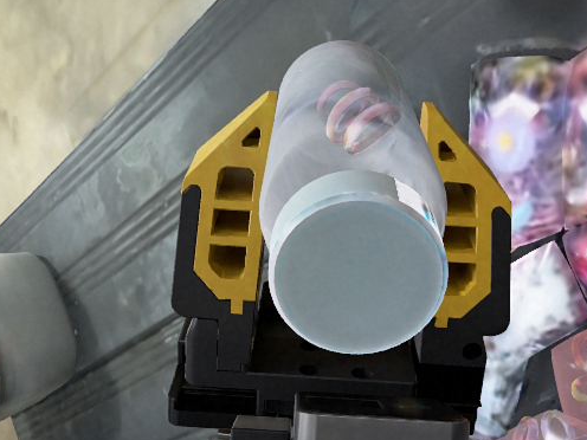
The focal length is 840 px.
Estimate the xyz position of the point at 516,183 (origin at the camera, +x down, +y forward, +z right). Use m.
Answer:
(-0.016, 0.379, 0.100)

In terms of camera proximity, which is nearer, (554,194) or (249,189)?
(249,189)

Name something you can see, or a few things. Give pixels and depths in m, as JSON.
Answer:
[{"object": "white tub", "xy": [11, 309], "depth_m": 0.649}]

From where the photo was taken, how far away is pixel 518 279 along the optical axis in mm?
385

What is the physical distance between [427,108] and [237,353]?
0.305 feet

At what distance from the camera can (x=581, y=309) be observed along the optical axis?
1.205 ft

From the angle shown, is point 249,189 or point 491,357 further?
point 491,357

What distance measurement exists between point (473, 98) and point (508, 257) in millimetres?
162

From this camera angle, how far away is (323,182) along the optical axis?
0.171 meters

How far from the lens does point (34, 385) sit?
0.650 meters

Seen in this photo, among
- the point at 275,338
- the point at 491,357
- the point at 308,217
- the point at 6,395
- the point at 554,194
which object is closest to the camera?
the point at 308,217

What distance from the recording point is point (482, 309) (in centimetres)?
24.9

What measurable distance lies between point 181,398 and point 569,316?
7.42 inches

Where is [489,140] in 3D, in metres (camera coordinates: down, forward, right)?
(-0.037, 0.387, 0.090)

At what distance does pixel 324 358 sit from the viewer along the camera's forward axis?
0.857 feet

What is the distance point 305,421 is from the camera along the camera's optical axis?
19.3 centimetres

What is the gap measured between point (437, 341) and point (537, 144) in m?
0.153

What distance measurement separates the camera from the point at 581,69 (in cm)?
36.1
